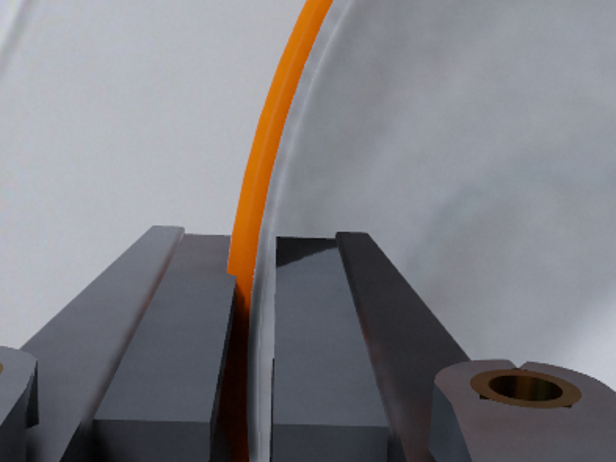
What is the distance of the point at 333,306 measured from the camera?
8.9cm

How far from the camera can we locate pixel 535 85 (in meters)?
0.193

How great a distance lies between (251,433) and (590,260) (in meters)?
0.125

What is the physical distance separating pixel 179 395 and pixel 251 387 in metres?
0.034

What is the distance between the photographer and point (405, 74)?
168mm

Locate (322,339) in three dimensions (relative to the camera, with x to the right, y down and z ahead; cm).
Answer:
(0.1, 0.9, 7.8)

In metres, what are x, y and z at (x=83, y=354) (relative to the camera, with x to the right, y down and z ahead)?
(-0.017, 0.009, 0.070)

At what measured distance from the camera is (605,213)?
20.5cm

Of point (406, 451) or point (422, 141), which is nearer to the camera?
point (406, 451)

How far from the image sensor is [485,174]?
0.632ft

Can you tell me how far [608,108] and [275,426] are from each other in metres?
0.161

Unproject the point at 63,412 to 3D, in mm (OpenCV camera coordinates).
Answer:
(-15, 11, 58)

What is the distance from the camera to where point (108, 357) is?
6.9cm

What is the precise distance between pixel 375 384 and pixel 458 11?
11.4 cm

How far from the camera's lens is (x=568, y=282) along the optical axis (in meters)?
0.198

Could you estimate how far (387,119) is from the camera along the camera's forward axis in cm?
17.0

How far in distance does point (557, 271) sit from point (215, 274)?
0.116m

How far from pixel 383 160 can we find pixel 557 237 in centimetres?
4.8

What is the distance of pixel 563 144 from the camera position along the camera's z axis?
0.659ft

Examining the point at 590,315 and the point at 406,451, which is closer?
the point at 406,451
